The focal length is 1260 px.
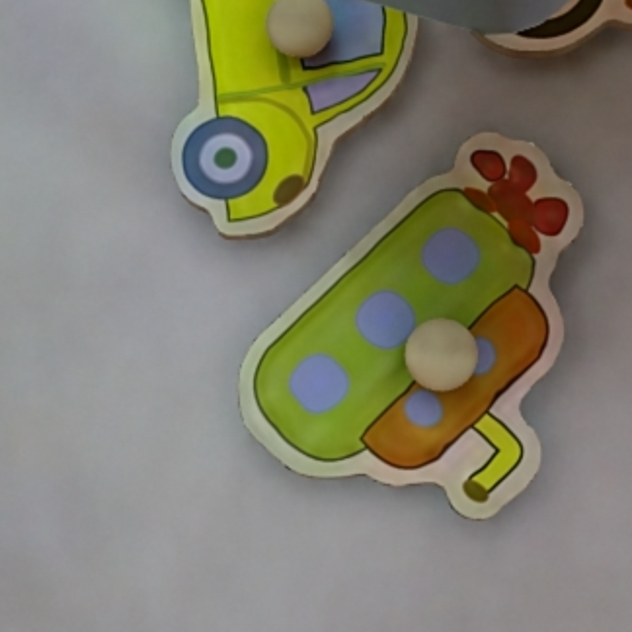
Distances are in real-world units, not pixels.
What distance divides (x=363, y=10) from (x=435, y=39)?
15mm

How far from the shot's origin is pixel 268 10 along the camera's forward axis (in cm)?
23.9

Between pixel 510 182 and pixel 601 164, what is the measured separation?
0.018m

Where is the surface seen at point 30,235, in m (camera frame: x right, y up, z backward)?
(-0.054, 0.015, -0.238)

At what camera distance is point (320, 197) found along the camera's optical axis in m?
0.235

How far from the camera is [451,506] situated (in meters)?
0.220

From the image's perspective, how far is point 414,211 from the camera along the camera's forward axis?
0.230 meters

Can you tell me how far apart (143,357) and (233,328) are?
0.056 ft

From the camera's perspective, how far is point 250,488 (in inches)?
8.88

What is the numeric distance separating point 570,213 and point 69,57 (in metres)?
0.101

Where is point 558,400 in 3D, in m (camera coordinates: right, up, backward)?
(0.043, -0.015, -0.225)

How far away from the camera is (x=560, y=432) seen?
22.4 centimetres

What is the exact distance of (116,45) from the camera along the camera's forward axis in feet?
0.801

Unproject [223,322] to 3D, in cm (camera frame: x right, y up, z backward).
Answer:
(-1.7, -0.1, -23.2)

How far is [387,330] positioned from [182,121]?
0.182 feet

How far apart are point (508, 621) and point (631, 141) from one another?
0.090 meters

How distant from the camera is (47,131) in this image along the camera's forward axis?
0.241 metres

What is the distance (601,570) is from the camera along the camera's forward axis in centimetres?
21.9
